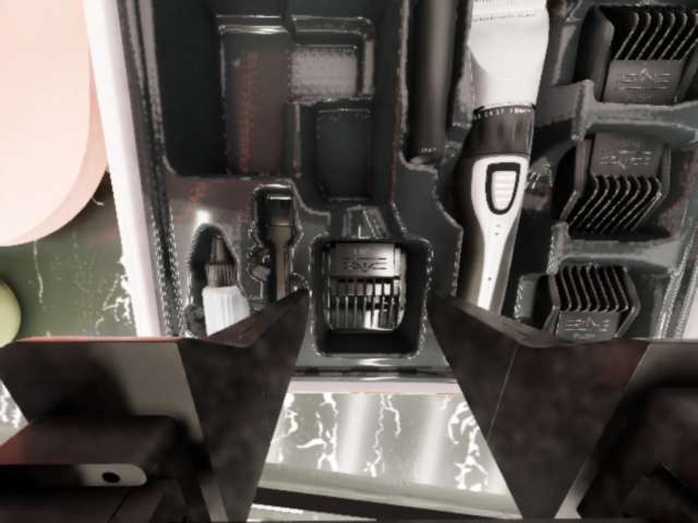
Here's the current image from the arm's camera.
up-down alignment to the black guide comb seen at 644,163, tool frame	Up 2.4 inches.
fingertip-to-black guide comb seen at 644,163 lateral offset	Right 5.2 inches.
end effector centering move for the black cylinder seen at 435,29	Right 1.1 inches / up 4.6 inches.
the point at 587,335 z-depth	4.9 inches.
